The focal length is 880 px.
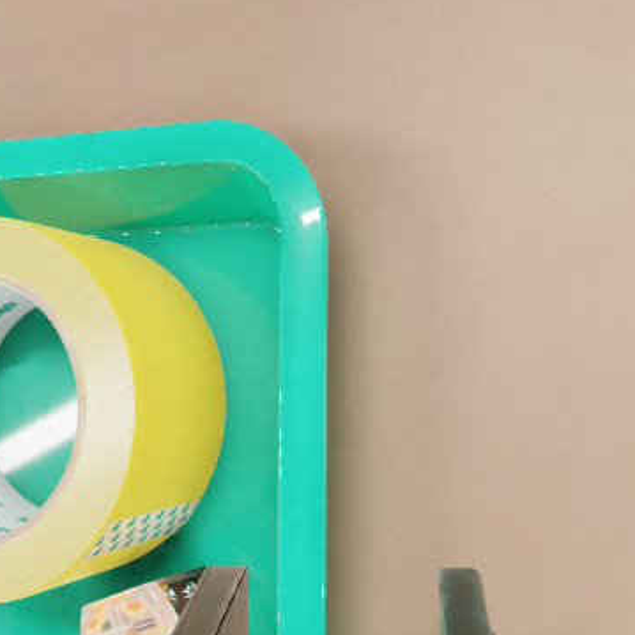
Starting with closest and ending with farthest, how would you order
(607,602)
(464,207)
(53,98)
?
(607,602), (464,207), (53,98)

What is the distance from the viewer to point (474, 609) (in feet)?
0.448

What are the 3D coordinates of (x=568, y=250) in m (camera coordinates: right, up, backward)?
(0.072, 0.019, -0.248)

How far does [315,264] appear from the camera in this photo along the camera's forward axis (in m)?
0.243

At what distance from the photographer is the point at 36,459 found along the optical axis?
1.025ft

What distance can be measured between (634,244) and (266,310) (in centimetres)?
11.3

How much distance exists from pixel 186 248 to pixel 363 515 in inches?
4.07

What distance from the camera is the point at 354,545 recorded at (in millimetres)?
268

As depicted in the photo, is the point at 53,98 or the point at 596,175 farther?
the point at 53,98

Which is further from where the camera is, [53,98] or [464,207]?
[53,98]

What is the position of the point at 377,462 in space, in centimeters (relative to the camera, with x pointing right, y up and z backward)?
(1.8, -4.4, -26.6)

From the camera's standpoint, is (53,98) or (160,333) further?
(53,98)

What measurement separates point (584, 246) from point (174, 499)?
0.142m

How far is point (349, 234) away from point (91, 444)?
98mm

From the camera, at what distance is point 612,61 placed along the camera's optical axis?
0.808 ft

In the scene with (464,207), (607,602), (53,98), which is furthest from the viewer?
(53,98)

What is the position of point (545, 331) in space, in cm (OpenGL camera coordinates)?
(6.5, -0.4, -24.9)

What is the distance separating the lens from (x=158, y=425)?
24.9 cm

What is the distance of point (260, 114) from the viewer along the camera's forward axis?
0.290 m

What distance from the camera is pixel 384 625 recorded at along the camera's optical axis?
0.861 feet

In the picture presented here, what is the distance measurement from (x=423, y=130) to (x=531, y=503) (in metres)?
0.115

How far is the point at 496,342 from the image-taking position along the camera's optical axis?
254 millimetres

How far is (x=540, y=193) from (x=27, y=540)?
17.4 centimetres
